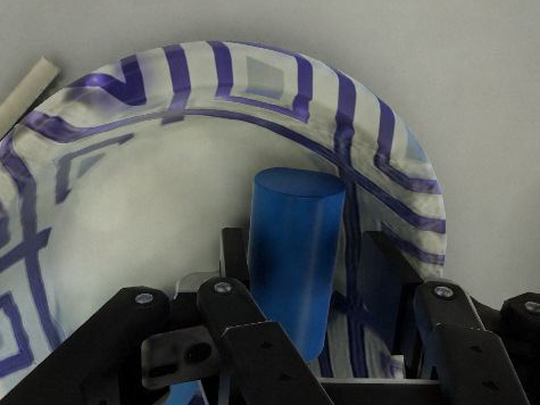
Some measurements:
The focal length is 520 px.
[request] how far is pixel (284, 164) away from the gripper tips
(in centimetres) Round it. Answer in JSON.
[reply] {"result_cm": 3}
